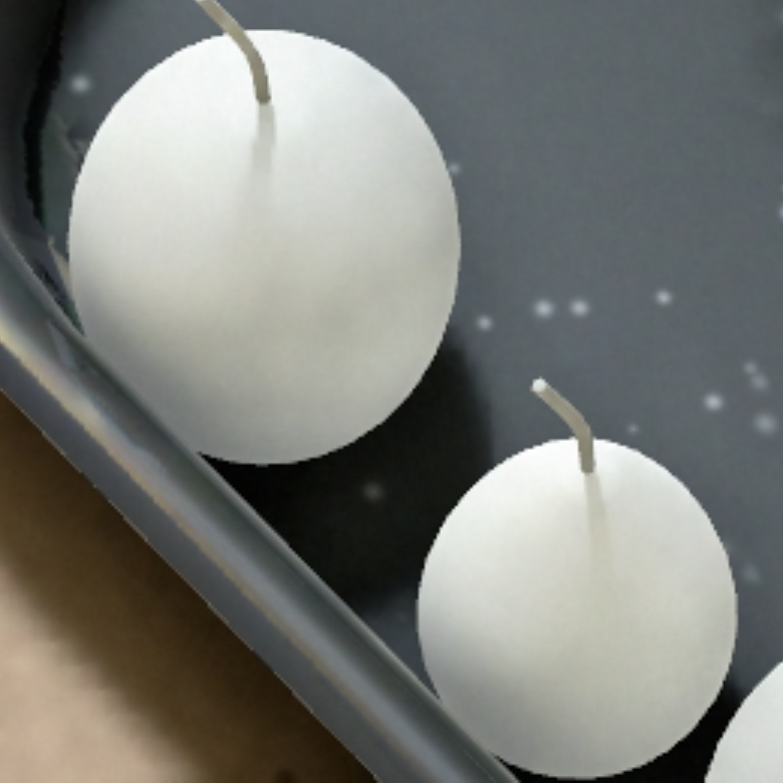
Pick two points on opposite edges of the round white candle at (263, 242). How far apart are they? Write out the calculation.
Actual span ≈ 3.2 cm
Opposite edges: (101, 126), (430, 362)
Apparent span = √((430 − 101)² + (362 − 126)²) = 405 px
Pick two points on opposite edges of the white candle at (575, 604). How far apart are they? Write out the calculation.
Actual span ≈ 2.5 cm
Opposite edges: (445, 518), (715, 698)
Apparent span = √((715 − 445)² + (698 − 518)²) = 324 px
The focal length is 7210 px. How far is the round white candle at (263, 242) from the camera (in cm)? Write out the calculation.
Distance from the camera = focal length × actual span / apparent span = 7210 × 3.2 / 405 = 57.0 cm
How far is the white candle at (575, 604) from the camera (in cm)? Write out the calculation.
Distance from the camera = focal length × actual span / apparent span = 7210 × 2.5 / 324 = 55.6 cm
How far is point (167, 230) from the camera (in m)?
0.559
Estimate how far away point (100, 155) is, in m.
0.568
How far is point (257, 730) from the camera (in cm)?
57.6
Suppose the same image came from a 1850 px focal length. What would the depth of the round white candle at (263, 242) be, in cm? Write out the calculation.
Distance from the camera = focal length × actual span / apparent span = 1850 × 3.2 / 405 = 14.6 cm
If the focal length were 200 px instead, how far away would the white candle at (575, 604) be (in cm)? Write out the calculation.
Distance from the camera = focal length × actual span / apparent span = 200 × 2.5 / 324 = 1.5 cm
